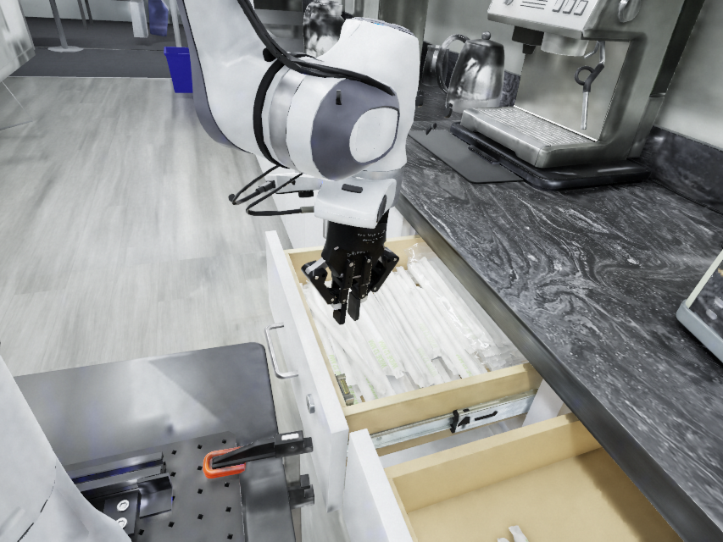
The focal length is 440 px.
The distance separating the wrapped straw at pixel 355,357 and the dark grey mat at pixel 464,167 is roughly 0.515 m.
In this photo, of the kettle at pixel 486,76 and point 684,124, the more distant one is the kettle at pixel 486,76.
The distance from the camera to the wrapped straw at pixel 355,357 is 0.609 m.
